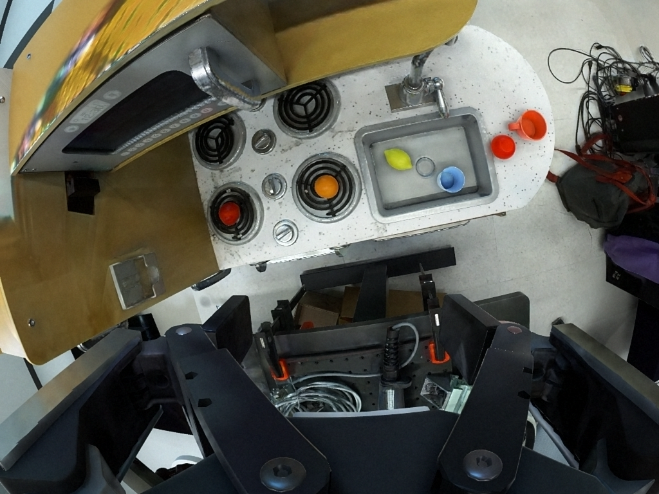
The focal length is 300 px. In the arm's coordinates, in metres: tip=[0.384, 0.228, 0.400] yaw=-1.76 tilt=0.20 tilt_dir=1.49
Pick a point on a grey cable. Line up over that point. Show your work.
Grey cable: at (293, 399)
Spot straight below the gripper: (378, 218)
Error right in the image: about -0.116 m
Error up in the image: about -0.276 m
Image right, in the arm's axes = (cos(yaw), sin(yaw)) = (cos(-1.76), sin(-1.76)) = (-0.188, -0.982)
Image up, in the arm's axes = (-sin(yaw), cos(yaw)) = (0.982, -0.188)
Move = error right * image right + error up * image up = -0.116 * (-0.188, -0.982) + (-0.276) * (0.982, -0.188) = (-0.249, 0.166) m
New position = tip + move = (0.384, 0.228) + (-0.249, 0.166) = (0.135, 0.394) m
Distance to move = sqrt((-0.249)^2 + 0.166^2) = 0.299 m
Lined up before moving (within 0.02 m)? 0.299 >= 0.02, so no
